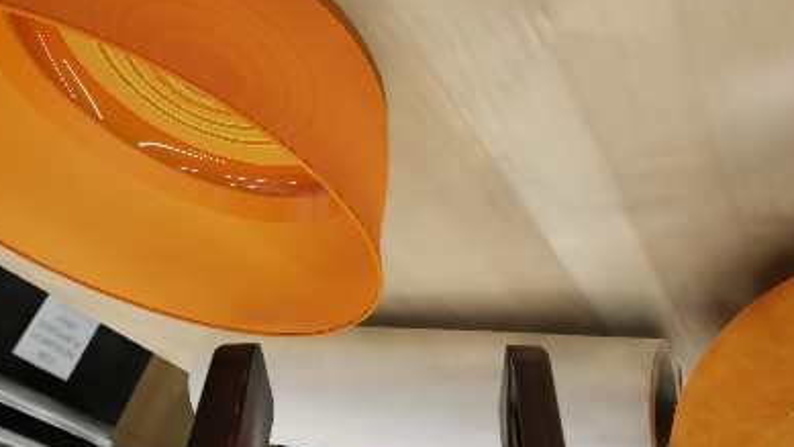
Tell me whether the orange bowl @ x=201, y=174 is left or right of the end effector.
Going by the photo, left.
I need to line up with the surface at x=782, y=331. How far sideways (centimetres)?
8.7cm right or so.
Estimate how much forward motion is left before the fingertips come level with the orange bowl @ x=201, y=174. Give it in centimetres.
The orange bowl @ x=201, y=174 is 8.9cm ahead.
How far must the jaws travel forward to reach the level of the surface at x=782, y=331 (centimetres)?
Around 2.1cm to go.
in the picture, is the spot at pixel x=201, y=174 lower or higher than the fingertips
The spot at pixel x=201, y=174 is higher in the picture.
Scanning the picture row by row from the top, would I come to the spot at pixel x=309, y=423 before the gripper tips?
No.
